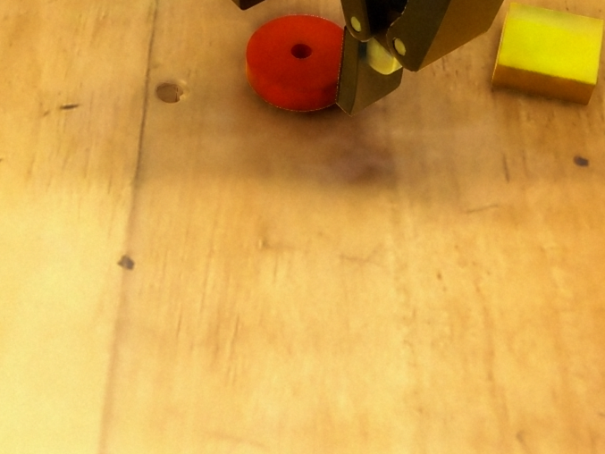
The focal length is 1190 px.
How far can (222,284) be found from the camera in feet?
1.124

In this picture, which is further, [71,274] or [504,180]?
[504,180]

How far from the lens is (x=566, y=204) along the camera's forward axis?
366 millimetres

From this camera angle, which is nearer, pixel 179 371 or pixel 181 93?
pixel 179 371

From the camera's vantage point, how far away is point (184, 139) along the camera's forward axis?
374 millimetres

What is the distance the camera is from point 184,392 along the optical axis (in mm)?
321

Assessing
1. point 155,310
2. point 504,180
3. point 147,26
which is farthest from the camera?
point 147,26

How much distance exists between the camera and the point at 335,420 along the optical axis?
319mm

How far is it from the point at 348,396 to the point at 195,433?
0.140ft

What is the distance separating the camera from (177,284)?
0.342 meters

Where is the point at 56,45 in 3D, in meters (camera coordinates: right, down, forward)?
(-0.083, -0.061, 0.397)

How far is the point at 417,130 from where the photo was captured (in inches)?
14.99

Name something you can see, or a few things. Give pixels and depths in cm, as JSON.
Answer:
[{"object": "yellow block", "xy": [564, 58], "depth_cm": 38.7}, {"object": "red disc", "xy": [283, 49], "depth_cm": 38.6}]

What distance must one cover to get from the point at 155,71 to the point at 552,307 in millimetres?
149

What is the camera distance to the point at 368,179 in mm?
368

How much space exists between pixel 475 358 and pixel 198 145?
11.0cm

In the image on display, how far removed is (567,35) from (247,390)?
0.538 ft

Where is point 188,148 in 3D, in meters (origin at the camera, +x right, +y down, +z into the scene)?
(-0.036, -0.025, 0.372)
